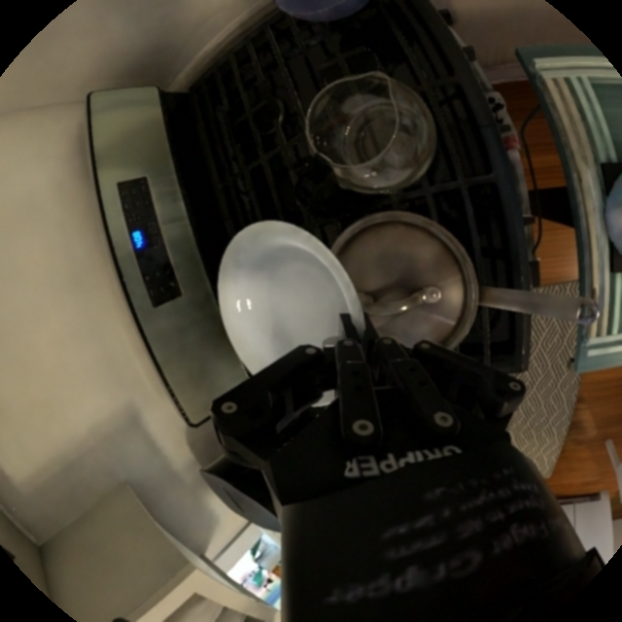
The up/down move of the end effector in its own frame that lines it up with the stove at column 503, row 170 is 14.7 cm up.
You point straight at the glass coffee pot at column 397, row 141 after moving 5.5 cm to the right and 14.1 cm up.
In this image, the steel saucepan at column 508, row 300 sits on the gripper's right.
